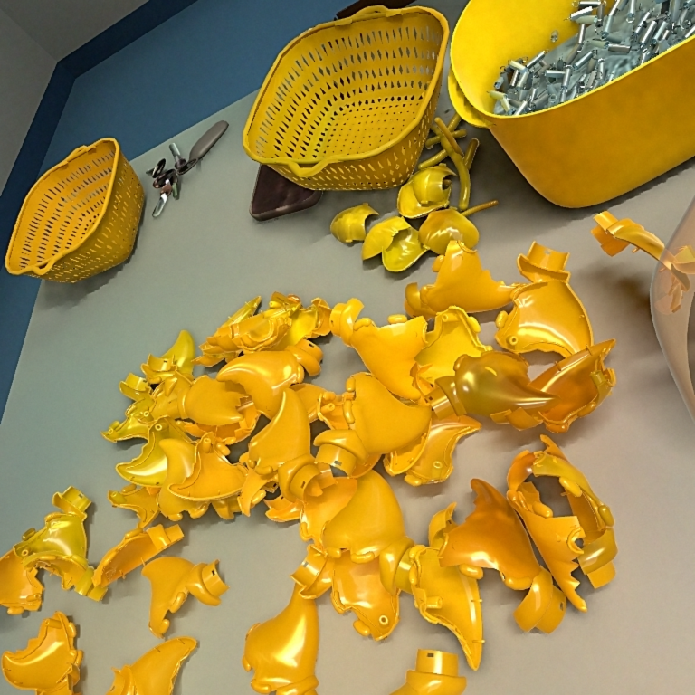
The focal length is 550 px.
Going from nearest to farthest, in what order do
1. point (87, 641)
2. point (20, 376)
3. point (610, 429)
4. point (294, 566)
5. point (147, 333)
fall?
1. point (610, 429)
2. point (294, 566)
3. point (87, 641)
4. point (147, 333)
5. point (20, 376)

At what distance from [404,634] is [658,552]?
0.145 meters

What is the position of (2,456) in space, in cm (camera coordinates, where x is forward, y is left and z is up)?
(60.8, 38.0, -12.0)

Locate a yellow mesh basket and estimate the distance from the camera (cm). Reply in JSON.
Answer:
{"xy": [349, 27], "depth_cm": 50.3}

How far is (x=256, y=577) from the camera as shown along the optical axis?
387 millimetres

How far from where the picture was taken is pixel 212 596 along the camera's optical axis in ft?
1.267

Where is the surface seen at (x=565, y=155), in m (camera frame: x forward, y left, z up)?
(0.331, -0.130, 0.115)

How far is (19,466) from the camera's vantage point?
0.584 metres

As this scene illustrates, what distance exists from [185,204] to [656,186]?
0.491 metres

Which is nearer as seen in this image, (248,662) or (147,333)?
(248,662)

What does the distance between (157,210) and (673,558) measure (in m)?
0.616

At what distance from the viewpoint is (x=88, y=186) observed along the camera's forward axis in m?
0.718

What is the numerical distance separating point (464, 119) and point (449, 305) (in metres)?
0.120

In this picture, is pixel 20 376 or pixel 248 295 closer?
pixel 248 295

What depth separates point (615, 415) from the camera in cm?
31.8

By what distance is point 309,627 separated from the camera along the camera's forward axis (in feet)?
1.123

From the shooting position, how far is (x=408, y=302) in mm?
383

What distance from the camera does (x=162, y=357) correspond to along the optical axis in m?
0.519
